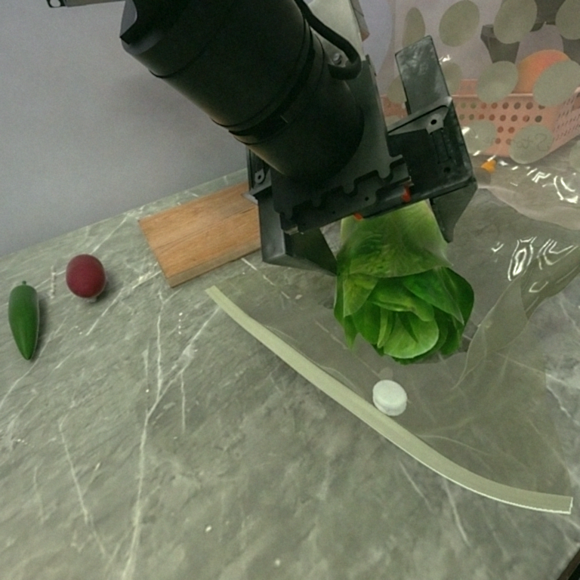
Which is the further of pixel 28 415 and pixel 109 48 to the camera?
pixel 109 48

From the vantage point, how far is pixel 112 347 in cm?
33.0

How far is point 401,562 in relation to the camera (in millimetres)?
165

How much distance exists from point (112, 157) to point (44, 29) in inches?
7.10

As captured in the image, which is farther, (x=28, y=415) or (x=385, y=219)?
(x=28, y=415)

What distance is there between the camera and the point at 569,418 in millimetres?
206

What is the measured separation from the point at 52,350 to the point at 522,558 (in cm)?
40.9

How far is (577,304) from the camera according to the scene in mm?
274

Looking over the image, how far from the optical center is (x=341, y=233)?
0.996ft

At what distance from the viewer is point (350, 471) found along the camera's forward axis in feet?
0.664

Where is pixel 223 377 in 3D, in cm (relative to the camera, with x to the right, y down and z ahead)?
(-5.6, 7.4, 27.6)

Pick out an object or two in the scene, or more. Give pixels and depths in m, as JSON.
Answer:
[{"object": "green fake jalapeno pepper", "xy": [27, 340], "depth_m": 0.338}, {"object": "dark red fake food", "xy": [88, 269], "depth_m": 0.388}, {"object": "board", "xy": [220, 235], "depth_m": 0.449}]

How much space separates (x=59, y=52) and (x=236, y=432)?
1.968ft

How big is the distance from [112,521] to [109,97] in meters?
0.600

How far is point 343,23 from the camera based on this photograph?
7.60 inches

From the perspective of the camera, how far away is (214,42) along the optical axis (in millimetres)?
109

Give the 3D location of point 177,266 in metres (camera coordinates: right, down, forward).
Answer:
(-0.137, -0.029, 0.402)

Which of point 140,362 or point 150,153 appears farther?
point 150,153
